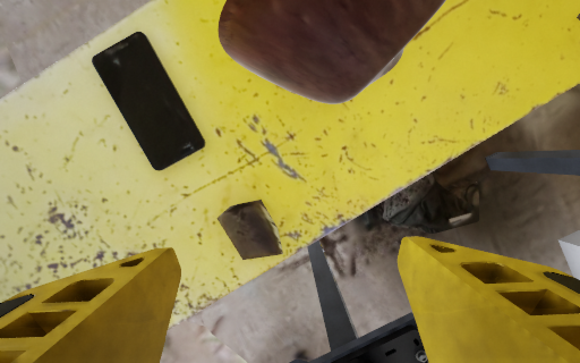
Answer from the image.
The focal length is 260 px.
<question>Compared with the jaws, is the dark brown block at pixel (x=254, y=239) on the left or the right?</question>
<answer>Hmm, left.</answer>
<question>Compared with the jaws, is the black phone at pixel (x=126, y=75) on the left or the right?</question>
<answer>Hmm, left.</answer>
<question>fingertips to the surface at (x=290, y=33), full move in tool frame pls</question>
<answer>In the gripper's frame, the offset from the fingertips to the surface at (x=290, y=33) is 0.2 in right, 2.5 in up and 6.5 in forward.</answer>
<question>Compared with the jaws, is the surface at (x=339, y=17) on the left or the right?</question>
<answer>Hmm, right.</answer>
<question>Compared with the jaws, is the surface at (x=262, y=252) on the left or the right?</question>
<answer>Hmm, left.</answer>
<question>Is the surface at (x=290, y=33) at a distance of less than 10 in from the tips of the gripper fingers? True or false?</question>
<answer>true</answer>
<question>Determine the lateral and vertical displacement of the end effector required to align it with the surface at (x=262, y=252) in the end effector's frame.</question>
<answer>The sideways and vertical offset from the gripper's axis to the surface at (x=262, y=252) is 1.2 in left and 6.4 in down.</answer>
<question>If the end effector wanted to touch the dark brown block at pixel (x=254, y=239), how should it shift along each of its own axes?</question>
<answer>It's 1.5 in left, 5.6 in down and 6.2 in forward.</answer>
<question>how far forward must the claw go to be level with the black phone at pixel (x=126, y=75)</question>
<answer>I'd say 10.3 in.</answer>
